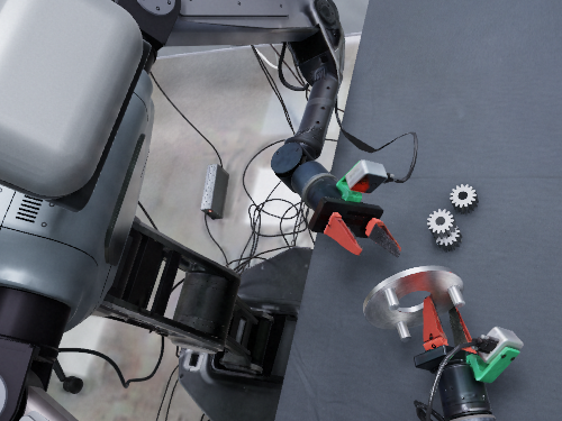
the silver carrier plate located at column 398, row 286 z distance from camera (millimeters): 701
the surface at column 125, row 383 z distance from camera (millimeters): 920
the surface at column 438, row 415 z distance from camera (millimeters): 699
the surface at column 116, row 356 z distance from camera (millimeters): 2255
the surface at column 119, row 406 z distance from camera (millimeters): 2144
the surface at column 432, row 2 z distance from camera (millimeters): 1124
